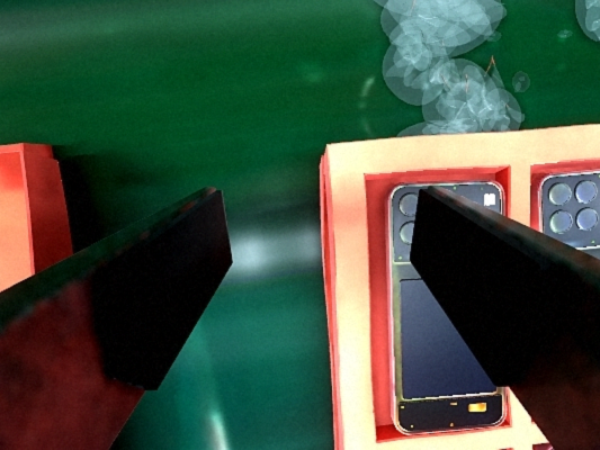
### What's the additional depth of the surface at column 36, row 266 compared with the surface at column 202, row 234? Tell me briefly.
8.8 cm farther.

### Distance of the surface at column 56, row 55 from the lens? Tell me briefly.
I'd estimate 20.9 cm.

### Can you tell how far the surface at column 215, row 214 is from the camera? Tell me briefly.
8.3 cm.

### quick q: the surface at column 278, row 281 under 40 cm from the cam?
yes

### What distance is the surface at column 524, row 69 from the camera at? Tell me briefly.
Roughly 19.9 cm from the viewpoint.

